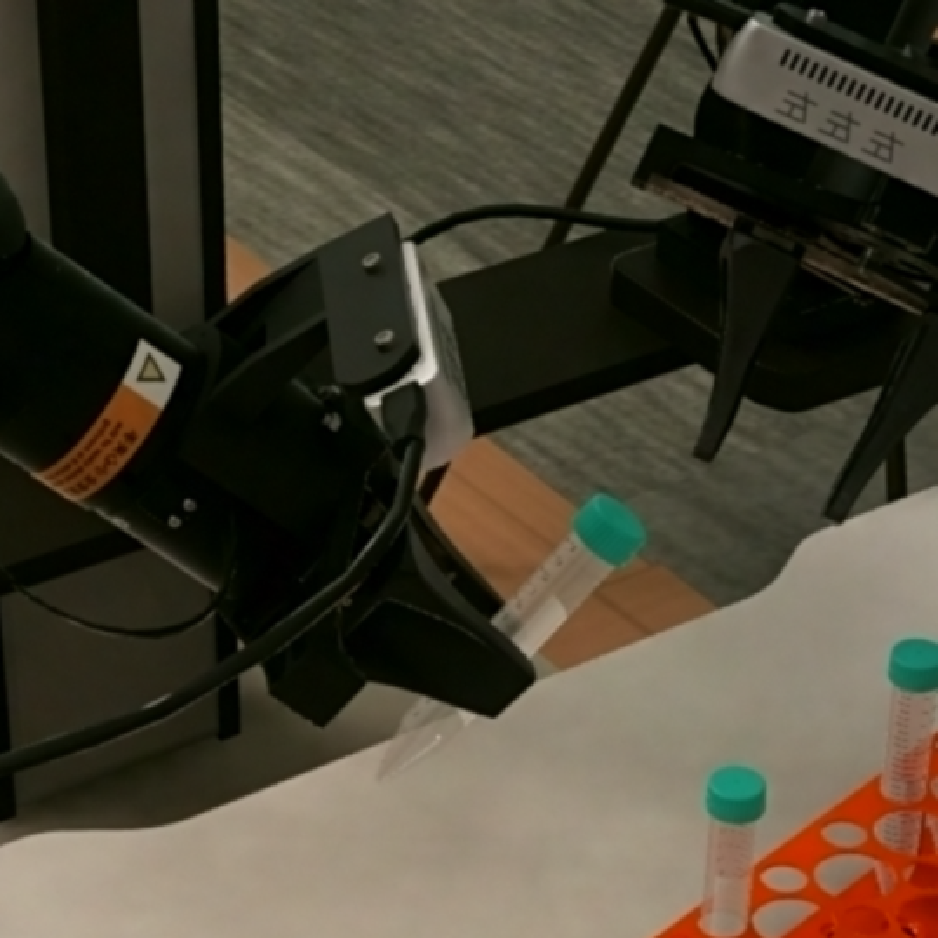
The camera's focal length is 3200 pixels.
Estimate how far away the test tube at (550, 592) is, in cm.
94.8
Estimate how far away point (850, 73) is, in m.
0.939
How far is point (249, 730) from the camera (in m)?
1.674
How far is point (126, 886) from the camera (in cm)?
125.6
